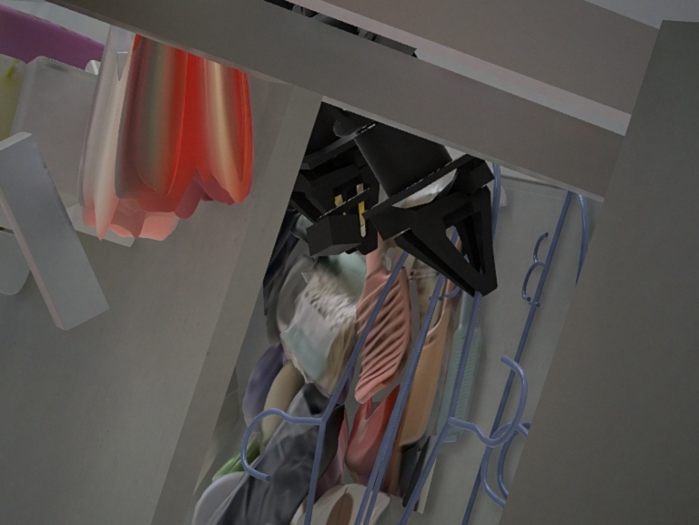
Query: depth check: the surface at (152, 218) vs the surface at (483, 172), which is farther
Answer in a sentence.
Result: The surface at (483, 172) is farther.
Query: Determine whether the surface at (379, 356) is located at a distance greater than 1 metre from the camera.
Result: yep
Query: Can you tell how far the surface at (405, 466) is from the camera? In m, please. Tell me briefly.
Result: About 2.3 metres.
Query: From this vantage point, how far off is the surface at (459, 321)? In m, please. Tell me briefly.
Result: 2.3 metres from the camera.
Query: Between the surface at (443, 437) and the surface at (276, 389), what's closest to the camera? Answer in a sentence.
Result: The closer one is the surface at (443, 437).
